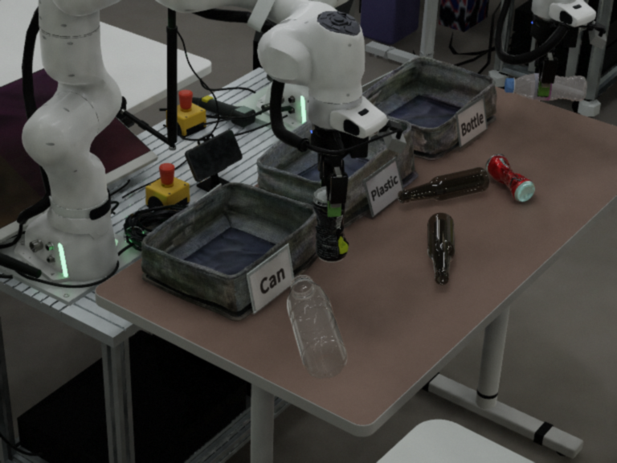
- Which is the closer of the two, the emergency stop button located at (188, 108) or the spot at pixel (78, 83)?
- the spot at pixel (78, 83)
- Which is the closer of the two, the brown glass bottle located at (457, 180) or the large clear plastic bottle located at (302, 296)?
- the large clear plastic bottle
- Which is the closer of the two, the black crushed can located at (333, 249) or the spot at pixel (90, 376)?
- the black crushed can located at (333, 249)
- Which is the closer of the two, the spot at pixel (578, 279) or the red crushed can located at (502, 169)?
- the red crushed can located at (502, 169)
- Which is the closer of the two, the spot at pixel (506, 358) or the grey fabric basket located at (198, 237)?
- the grey fabric basket located at (198, 237)
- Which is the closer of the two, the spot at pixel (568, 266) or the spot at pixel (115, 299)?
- the spot at pixel (115, 299)
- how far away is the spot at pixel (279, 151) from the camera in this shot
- 272 cm
